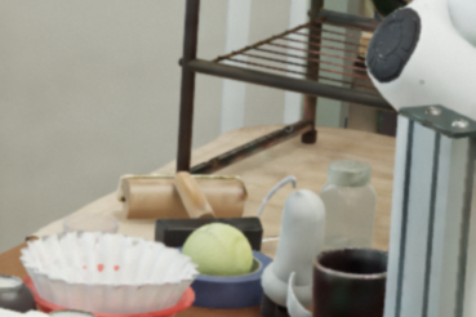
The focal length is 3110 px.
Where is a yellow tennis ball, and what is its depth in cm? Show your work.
Pixel: (208, 249)
Edge pixels: (181, 249), (251, 249)
Size in the image = 251 - 181 = 70 px
True size ≈ 6.3 cm
Depth = focal length · true size / size in the image = 3110 · 6.3 / 70 = 279.9 cm
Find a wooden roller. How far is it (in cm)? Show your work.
Pixel: (222, 195)
Edge pixels: (117, 197), (247, 193)
Size in the image = √((247 - 117)² + (197 - 193)²) = 130 px
True size ≈ 12.8 cm
Depth = focal length · true size / size in the image = 3110 · 12.8 / 130 = 306.2 cm
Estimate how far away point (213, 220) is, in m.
2.936
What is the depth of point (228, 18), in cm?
446.0
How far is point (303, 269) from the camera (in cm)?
275.6
